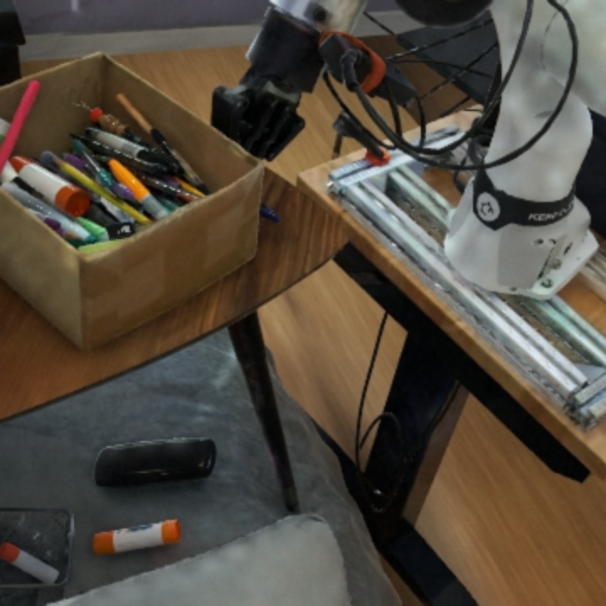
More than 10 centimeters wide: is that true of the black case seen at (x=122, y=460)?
No.

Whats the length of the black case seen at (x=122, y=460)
around 16.2 centimeters

